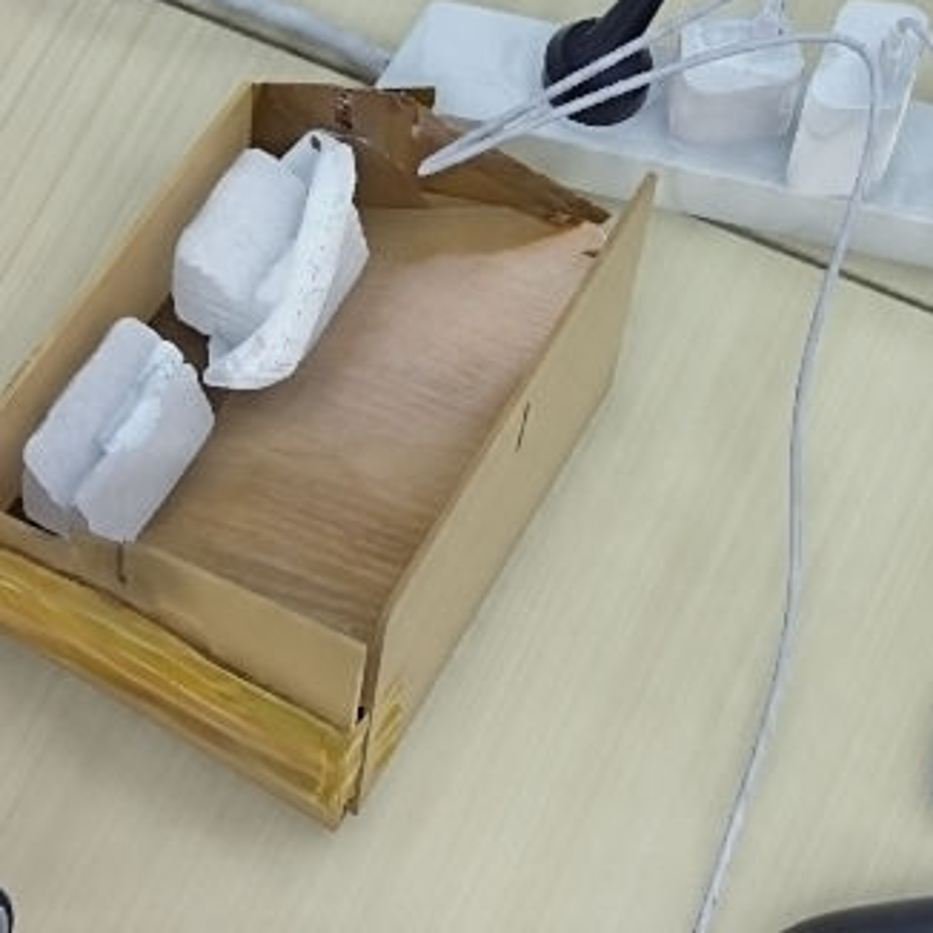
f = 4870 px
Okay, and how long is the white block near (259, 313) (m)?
It's about 0.08 m long.
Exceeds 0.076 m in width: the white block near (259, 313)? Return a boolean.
False
